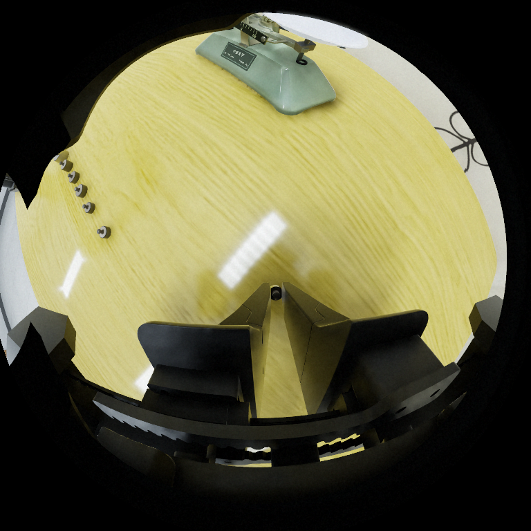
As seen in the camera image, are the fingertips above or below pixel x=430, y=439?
The fingertips appear above pixel x=430, y=439 in the camera image.

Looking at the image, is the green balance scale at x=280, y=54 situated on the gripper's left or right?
It's right for the green balance scale at x=280, y=54.

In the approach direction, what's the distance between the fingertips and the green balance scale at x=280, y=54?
Something like 0.063m.

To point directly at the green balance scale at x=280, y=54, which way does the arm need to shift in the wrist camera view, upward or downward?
It's up.

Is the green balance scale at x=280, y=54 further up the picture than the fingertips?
Yes.

